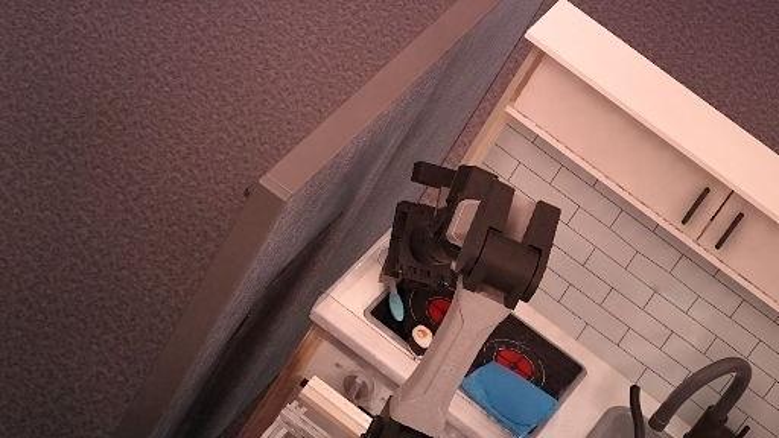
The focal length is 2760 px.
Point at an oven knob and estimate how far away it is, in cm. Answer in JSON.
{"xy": [356, 387], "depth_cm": 359.8}
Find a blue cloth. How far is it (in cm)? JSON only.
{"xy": [492, 394], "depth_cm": 360.5}
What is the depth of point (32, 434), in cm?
411.5
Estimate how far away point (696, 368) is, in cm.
370.6
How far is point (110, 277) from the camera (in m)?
4.420
